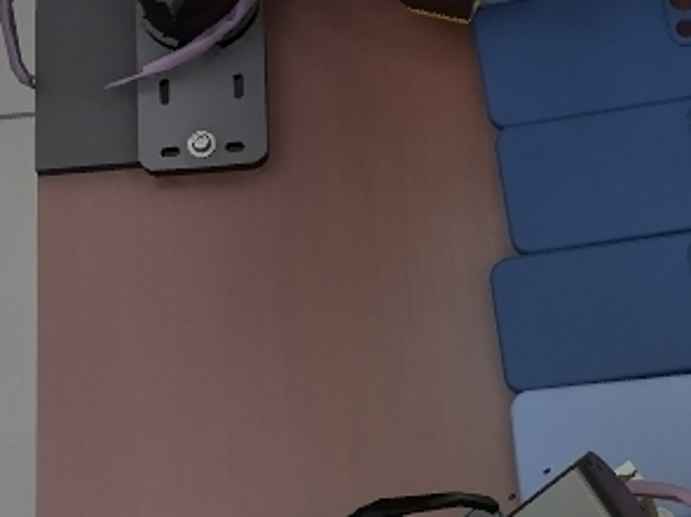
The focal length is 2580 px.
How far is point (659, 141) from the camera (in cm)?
135.6
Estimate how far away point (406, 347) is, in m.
1.335
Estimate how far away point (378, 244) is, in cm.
136.0
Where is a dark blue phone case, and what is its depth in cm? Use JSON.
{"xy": [565, 164], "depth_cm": 135.6}
